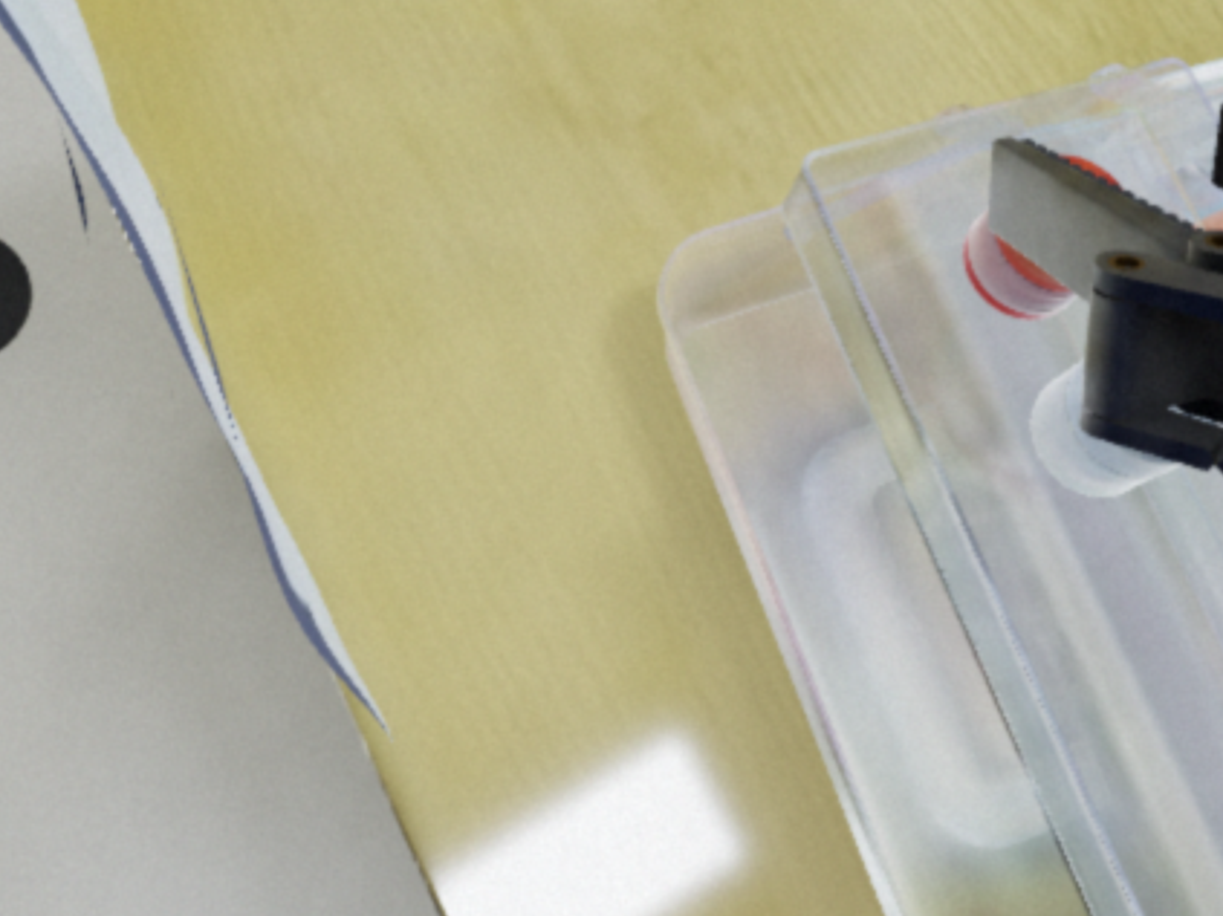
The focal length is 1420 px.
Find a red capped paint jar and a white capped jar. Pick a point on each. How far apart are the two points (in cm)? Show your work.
Red capped paint jar: pixel (1019, 296), depth ≈ 36.5 cm
White capped jar: pixel (1068, 452), depth ≈ 34.8 cm
Gap across the image ≈ 3.9 cm
Depth gap = 36.5 − 34.8 = 1.7 cm
Total distance = √(gap across the image² + depth gap²) = √(3.9² + 1.7²) = 4.3 cm
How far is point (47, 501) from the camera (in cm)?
111.6
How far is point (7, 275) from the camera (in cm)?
116.9
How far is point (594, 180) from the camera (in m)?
0.488
